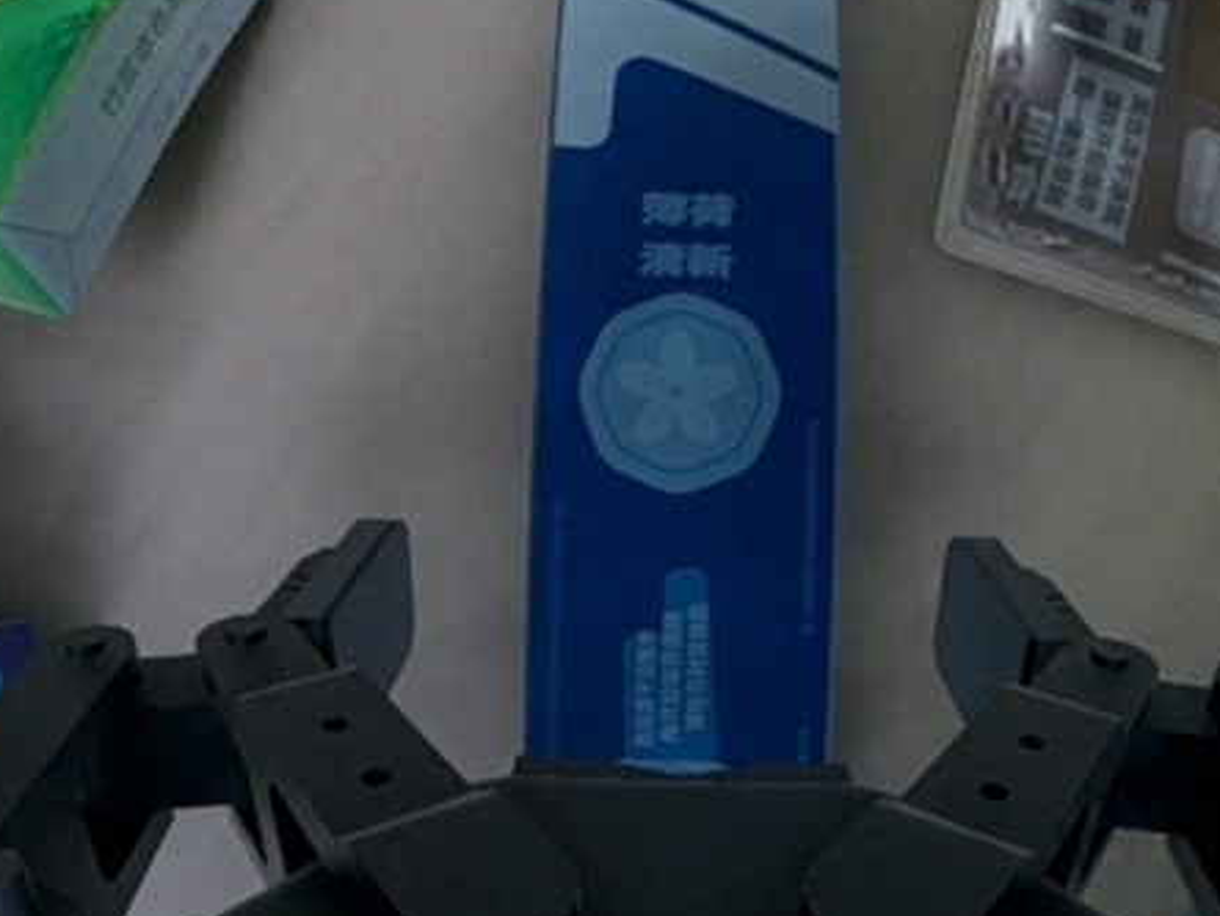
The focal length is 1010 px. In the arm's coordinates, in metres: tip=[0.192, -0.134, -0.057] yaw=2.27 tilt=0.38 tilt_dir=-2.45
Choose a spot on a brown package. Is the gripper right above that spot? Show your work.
Brown package: at (1160, 211)
Spot straight below the gripper: (674, 572)
Gap right in the image: about 0.105 m
Gap up in the image: about 0.079 m
Image right, in the arm's axes = (cos(yaw), sin(yaw)) = (cos(2.27), sin(2.27)) = (-0.644, 0.765)
Image up, in the arm's axes = (-sin(yaw), cos(yaw)) = (-0.765, -0.644)
Move = gap right * image right + gap up * image up = 0.105 * (-0.644, 0.765) + 0.079 * (-0.765, -0.644) = (-0.128, 0.029) m
Target = tip + move = (0.192, -0.134) + (-0.128, 0.029) = (0.064, -0.105) m
Distance to move = sqrt((-0.128)^2 + 0.029^2) = 0.131 m
Lined up (within 0.02 m)? 0.131 >= 0.02, so no
